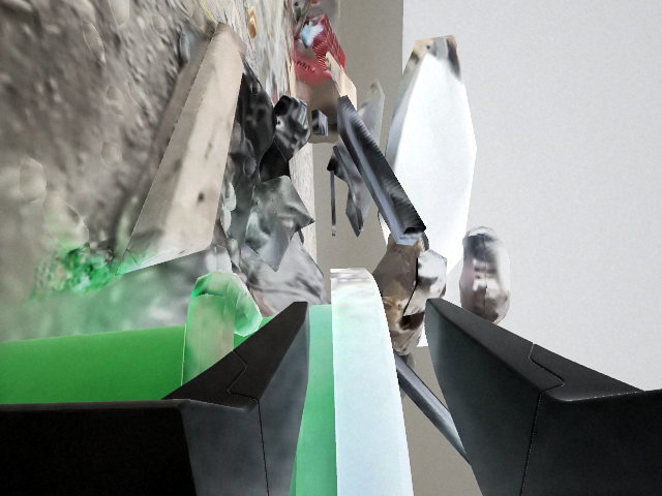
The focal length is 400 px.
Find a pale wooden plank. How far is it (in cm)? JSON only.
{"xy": [189, 163], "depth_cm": 41.6}
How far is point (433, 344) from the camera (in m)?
0.10
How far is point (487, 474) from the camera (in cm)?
7.7
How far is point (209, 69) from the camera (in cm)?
51.3
